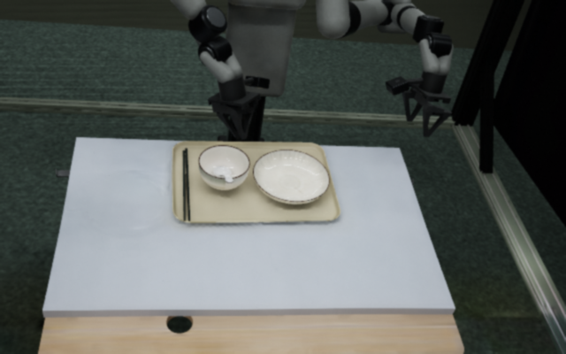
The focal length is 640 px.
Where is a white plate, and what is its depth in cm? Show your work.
Pixel: (284, 165)
Edges: (254, 177), (329, 177)
Span in the image = 329 - 254 = 75 px
Actual span ≈ 18.0 cm
Distance = focal length × actual span / span in the image = 640 × 18.0 / 75 = 153.6 cm
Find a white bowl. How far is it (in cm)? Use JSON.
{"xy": [241, 163], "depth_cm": 149.0}
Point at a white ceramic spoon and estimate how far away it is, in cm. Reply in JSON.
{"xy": [220, 173], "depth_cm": 148.6}
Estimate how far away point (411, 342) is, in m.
1.26
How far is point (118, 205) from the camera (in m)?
1.40
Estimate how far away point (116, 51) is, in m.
2.91
